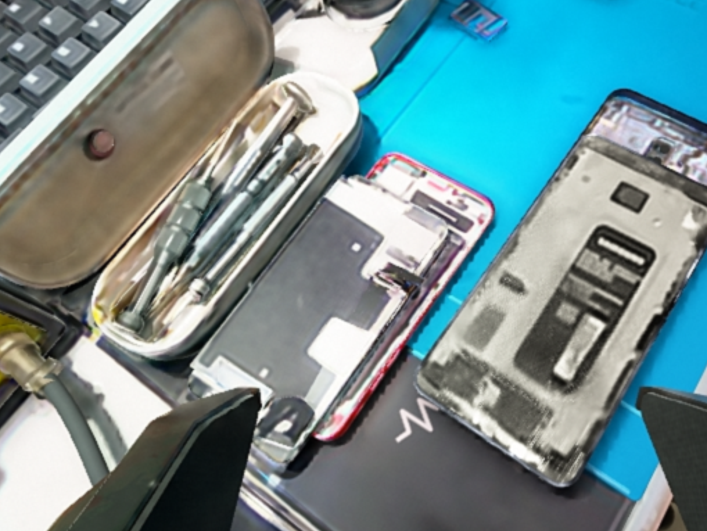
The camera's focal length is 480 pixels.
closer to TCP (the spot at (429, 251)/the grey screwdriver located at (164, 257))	The spot at (429, 251)
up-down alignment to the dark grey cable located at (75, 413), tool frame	55 mm down
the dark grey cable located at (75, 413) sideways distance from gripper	143 mm to the left
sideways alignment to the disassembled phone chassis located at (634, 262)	91 mm to the right
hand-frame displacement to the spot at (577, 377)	59 mm to the right, 43 mm down and 79 mm forward
